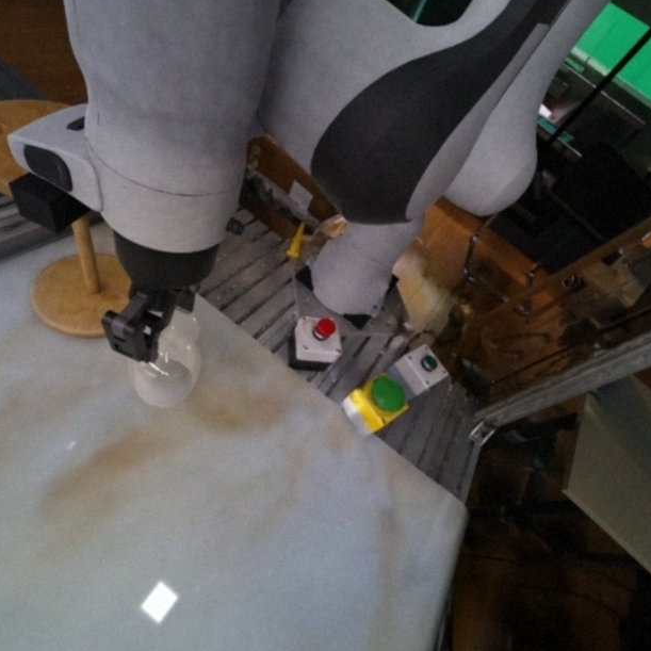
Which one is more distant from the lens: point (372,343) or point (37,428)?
Point (372,343) is farther.
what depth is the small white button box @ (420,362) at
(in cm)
It's about 61.8 cm away.
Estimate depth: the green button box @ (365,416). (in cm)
It's 54.6 cm away.
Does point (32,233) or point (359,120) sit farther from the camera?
Point (32,233) is further away.
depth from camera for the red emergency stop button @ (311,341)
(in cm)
Around 55.6 cm.
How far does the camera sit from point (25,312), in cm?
That's 47.3 cm.
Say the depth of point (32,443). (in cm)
I'd estimate 39.8 cm.
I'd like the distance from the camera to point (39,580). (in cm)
That's 34.2 cm.
